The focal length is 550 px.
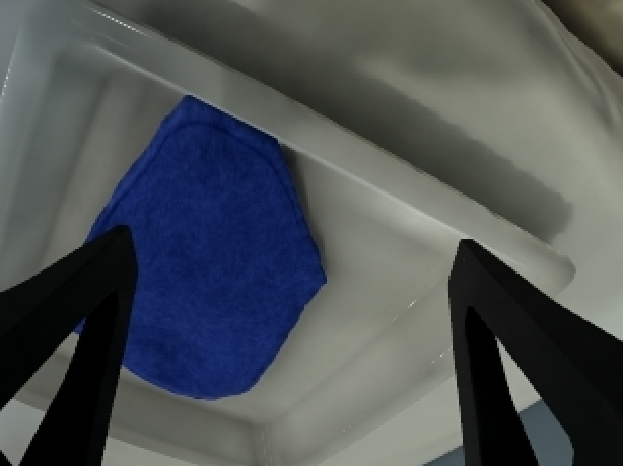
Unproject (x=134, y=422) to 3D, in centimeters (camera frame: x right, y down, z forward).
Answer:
(-11.6, 12.7, 33.5)

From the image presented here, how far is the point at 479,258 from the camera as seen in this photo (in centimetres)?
10.2

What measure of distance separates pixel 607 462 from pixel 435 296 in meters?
0.22

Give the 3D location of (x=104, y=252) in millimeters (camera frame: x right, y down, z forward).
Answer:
(-39, 4, 97)

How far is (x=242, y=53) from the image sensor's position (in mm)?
197

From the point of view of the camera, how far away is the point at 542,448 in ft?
1.15

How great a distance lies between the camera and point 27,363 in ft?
0.23

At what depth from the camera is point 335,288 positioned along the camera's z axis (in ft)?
0.91

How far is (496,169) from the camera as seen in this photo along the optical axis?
23.5 centimetres

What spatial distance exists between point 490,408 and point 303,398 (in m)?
0.26

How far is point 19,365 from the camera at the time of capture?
0.221 feet

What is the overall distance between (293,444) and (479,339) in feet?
0.92

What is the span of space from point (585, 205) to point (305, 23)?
6.49 inches

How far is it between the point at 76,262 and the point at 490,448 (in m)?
0.08

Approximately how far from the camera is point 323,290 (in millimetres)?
277

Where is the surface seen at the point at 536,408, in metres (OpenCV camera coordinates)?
(0.169, 0.133, 0.372)

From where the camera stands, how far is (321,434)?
0.33 m
